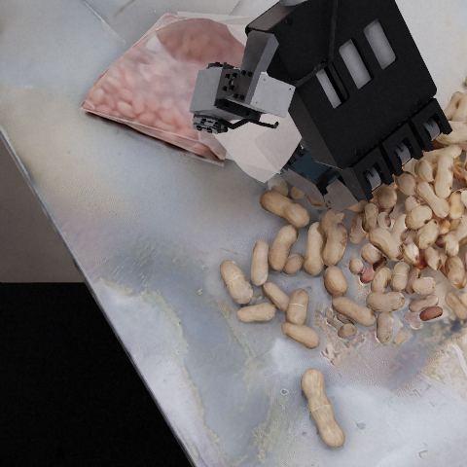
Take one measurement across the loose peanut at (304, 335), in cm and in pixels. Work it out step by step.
Physical size ≈ 3.3 cm
Endpoints: (283, 322), (318, 344)
Size in the image = sqrt((318 - 283)^2 + (344 - 322)^2) = 41 px
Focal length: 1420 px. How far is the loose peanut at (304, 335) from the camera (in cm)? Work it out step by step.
Distance = focal length * physical size / size in the image = 1420 * 3.3 / 41 = 114.3 cm
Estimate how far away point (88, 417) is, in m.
1.50
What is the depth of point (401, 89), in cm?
104.1
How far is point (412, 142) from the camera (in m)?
1.05
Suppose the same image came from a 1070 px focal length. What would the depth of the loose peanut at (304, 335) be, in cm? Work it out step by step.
Distance = focal length * physical size / size in the image = 1070 * 3.3 / 41 = 86.1 cm
